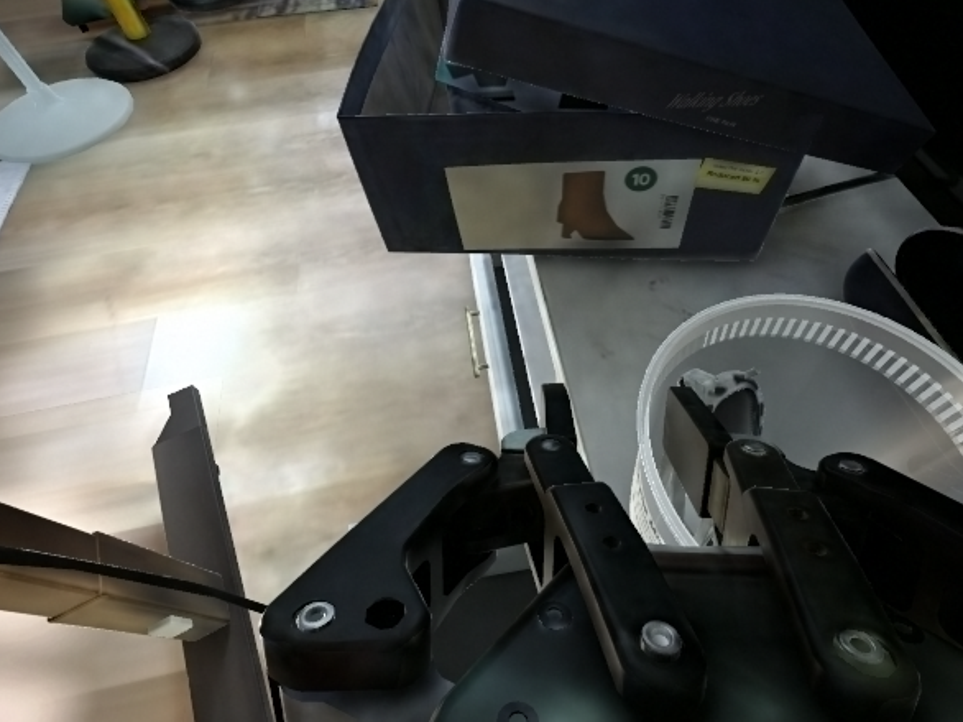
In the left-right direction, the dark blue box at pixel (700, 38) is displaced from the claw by 2.4 in to the right.
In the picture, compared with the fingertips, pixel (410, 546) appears lower.
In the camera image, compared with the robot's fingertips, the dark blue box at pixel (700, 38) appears higher.
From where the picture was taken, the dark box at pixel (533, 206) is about 13.9 in away.
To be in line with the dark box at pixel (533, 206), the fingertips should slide 0.8 in to the left.
